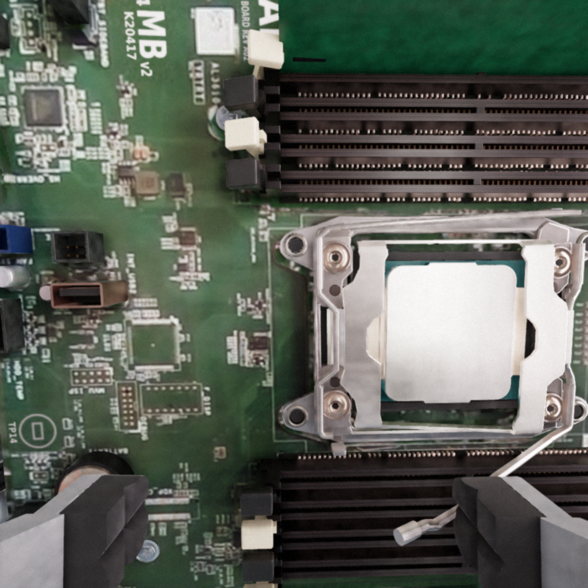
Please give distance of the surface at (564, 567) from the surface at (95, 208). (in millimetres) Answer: ~142 mm
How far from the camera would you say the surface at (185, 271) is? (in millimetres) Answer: ~104 mm
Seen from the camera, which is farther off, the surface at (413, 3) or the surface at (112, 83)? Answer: the surface at (112, 83)
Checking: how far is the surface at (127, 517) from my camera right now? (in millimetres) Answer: ~72 mm
